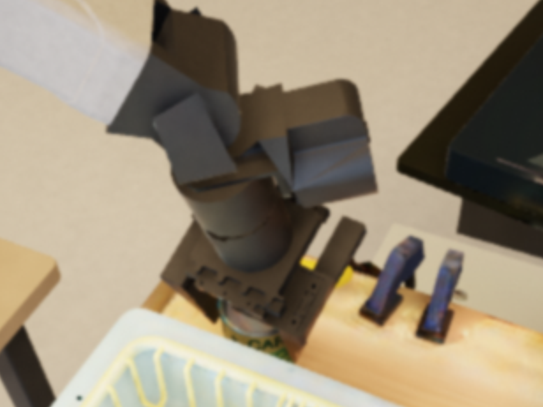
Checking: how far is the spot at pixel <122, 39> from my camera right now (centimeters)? around 43.6 cm
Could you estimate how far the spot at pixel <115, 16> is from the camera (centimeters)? around 44.2 cm
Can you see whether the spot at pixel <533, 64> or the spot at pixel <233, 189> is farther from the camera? the spot at pixel <533, 64>
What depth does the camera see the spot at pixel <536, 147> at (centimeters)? around 94.2 cm
